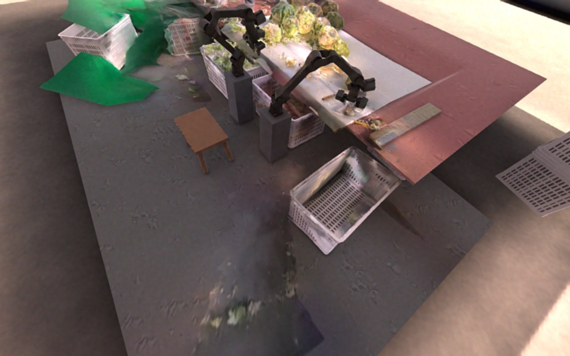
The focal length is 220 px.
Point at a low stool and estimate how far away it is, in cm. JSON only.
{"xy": [205, 130], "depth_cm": 135.3}
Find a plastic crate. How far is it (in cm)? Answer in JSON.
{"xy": [345, 183], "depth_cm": 145.5}
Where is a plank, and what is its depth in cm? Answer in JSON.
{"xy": [382, 135], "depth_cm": 122.4}
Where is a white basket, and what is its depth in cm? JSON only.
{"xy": [216, 75], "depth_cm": 181.6}
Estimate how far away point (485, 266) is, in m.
1.219
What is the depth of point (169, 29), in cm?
202.8
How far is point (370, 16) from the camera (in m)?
2.118
